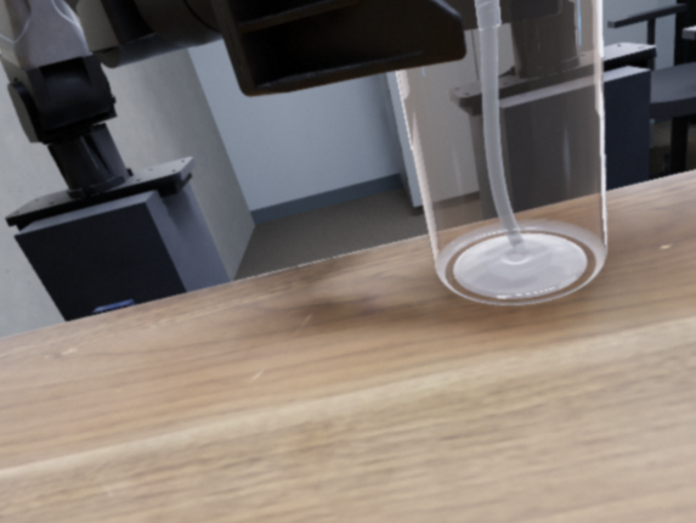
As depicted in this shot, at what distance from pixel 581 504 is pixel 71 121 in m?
0.536

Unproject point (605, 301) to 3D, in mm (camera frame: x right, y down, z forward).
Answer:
(93, 14, 177)

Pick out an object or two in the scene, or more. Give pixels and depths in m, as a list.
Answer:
- clear dispenser bottle (526, 224): 0.167 m

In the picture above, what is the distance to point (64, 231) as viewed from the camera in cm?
49.6

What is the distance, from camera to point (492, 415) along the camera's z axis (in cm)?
14.5

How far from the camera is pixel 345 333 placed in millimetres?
199

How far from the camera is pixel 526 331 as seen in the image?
0.173 meters

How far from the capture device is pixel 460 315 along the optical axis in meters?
0.191

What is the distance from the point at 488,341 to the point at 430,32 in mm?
104

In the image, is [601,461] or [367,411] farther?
[367,411]

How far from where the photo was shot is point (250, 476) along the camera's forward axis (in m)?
0.148

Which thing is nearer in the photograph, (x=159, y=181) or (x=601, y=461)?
(x=601, y=461)

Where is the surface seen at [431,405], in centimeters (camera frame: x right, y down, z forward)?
(2.6, 4.5, 15.4)

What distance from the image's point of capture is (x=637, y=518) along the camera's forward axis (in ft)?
0.359

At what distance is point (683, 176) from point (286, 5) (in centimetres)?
21.0

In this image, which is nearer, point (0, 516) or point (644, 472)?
point (644, 472)

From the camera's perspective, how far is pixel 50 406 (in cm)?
20.7
